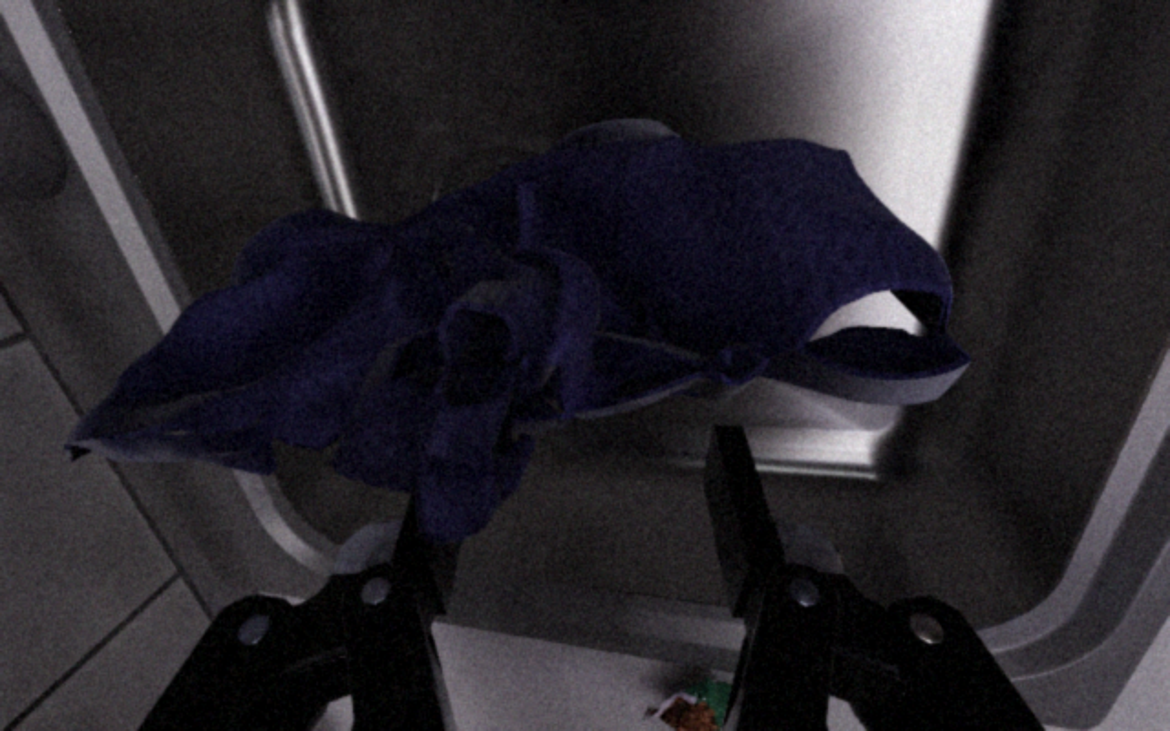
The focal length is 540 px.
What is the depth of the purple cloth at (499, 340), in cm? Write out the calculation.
Actual size ≈ 20.0 cm
Edges: (102, 458), (906, 221)
Apparent size = √((906 - 102)² + (458 - 221)²) = 838 px
Depth = focal length · actual size / apparent size = 540 · 20.0 / 838 = 12.9 cm
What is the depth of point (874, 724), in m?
0.10
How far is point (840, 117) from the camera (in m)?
0.28
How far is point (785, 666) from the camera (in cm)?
8.3
